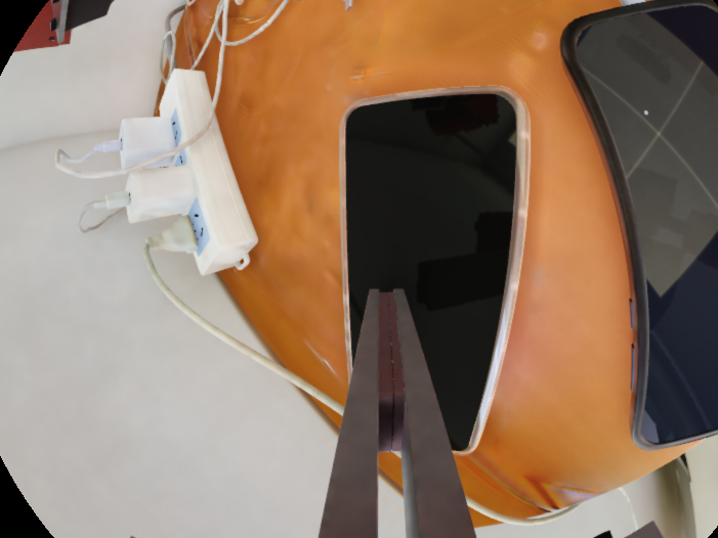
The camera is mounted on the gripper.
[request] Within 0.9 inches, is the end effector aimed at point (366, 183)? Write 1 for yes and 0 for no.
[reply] 0
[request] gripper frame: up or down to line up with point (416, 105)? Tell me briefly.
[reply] Shift up.
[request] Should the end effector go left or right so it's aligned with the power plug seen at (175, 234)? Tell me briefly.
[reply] From what I can see, left.
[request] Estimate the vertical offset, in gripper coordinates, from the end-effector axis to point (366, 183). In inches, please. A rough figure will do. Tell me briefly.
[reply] It's 2 inches up.
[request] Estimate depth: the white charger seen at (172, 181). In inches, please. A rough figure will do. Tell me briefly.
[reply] Depth: 6 inches.
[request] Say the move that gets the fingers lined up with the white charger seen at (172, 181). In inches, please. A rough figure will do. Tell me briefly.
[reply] Go 6 inches to the left and 2 inches up.
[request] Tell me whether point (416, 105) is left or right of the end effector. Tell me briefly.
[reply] Right for point (416, 105).
